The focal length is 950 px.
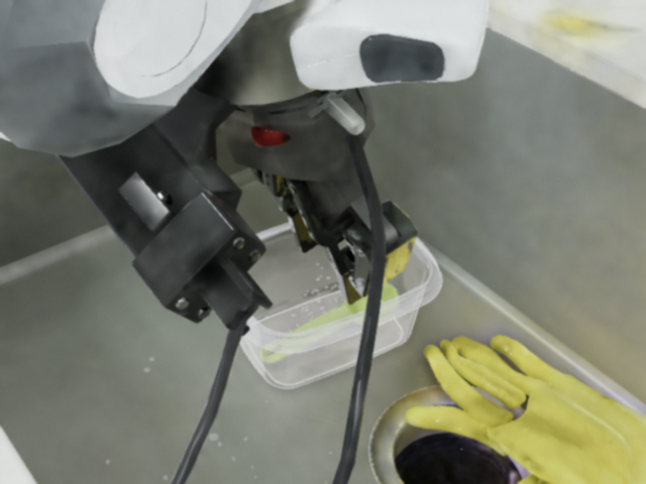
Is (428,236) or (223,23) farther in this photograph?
(428,236)

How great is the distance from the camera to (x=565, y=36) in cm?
60.0

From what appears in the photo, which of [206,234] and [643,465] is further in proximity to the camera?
[643,465]

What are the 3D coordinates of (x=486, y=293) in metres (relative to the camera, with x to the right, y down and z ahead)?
(0.128, 0.041, 0.750)

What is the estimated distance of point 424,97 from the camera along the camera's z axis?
0.731 metres

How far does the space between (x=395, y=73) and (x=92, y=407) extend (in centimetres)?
40.4

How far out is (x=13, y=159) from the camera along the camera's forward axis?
0.725 metres

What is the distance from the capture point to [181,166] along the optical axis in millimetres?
353

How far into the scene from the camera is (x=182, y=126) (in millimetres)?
365

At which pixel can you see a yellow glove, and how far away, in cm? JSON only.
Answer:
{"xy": [577, 427], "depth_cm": 63.0}

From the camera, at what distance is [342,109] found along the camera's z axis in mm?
376

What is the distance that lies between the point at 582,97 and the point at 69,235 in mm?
427

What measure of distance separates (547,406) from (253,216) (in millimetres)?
316

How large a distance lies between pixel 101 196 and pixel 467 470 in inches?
16.58

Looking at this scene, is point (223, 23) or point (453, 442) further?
point (453, 442)

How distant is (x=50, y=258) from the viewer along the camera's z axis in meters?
0.785

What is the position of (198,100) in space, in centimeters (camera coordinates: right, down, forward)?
(-4.9, -5.6, 37.4)

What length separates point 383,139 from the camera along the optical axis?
793mm
